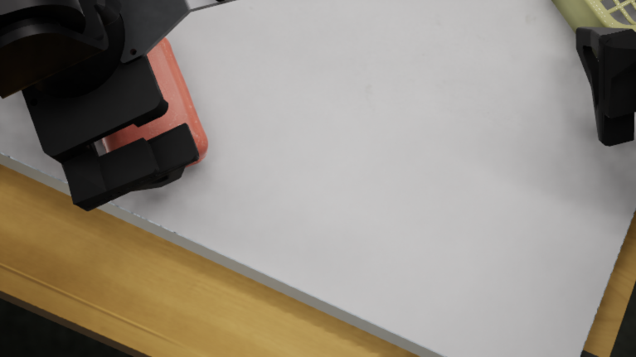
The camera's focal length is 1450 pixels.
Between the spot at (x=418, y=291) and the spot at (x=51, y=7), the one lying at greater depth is the spot at (x=418, y=291).
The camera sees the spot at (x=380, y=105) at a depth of 85.5 cm.
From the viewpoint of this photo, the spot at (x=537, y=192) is 84.6 cm away.
